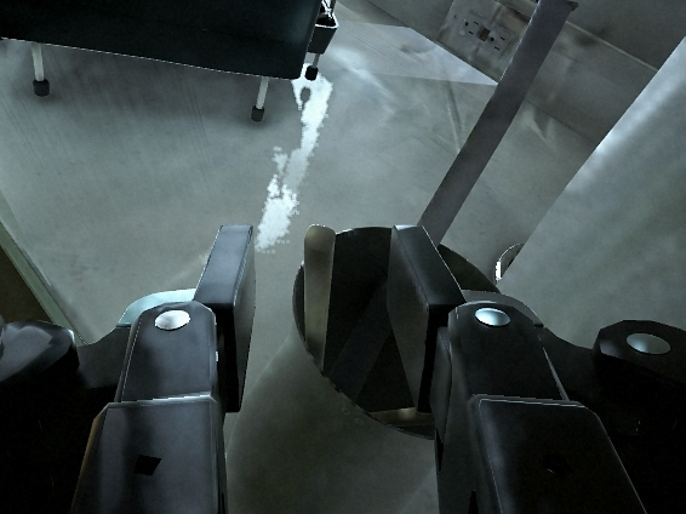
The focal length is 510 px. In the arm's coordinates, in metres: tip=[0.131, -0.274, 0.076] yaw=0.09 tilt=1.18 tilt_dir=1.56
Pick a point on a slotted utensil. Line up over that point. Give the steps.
Slotted utensil: at (435, 212)
Where the gripper would land: (306, 294)
Error right in the picture ≈ 0.053 m
Error up in the picture ≈ 0.057 m
Picture right, in the arm's axes = (cos(yaw), sin(yaw)) = (cos(0.09), sin(0.09)) = (0.996, 0.090)
Picture up, in the arm's axes = (-sin(yaw), cos(yaw)) = (-0.090, 0.996)
Move = error right × picture right + error up × picture up = 0.053 × (0.996, 0.090) + 0.057 × (-0.090, 0.996) = (0.048, 0.062) m
Target = tip + move = (0.131, -0.274) + (0.048, 0.062) = (0.179, -0.212) m
Distance to move = √(0.048² + 0.062²) = 0.078 m
Already lined up (within 0.02 m)? 0.078 ≥ 0.02, so no
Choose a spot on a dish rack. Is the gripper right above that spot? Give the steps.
Dish rack: at (326, 30)
Where the gripper would land: (306, 294)
Error right in the picture ≈ 0.057 m
Error up in the picture ≈ 0.428 m
Picture right, in the arm's axes = (cos(yaw), sin(yaw)) = (cos(0.09), sin(0.09)) = (0.996, 0.090)
Picture up, in the arm's axes = (-sin(yaw), cos(yaw)) = (-0.090, 0.996)
Move = error right × picture right + error up × picture up = 0.057 × (0.996, 0.090) + 0.428 × (-0.090, 0.996) = (0.018, 0.431) m
Target = tip + move = (0.131, -0.274) + (0.018, 0.431) = (0.149, 0.157) m
Distance to move = √(0.018² + 0.431²) = 0.431 m
Lined up (within 0.02 m)? 0.431 ≥ 0.02, so no
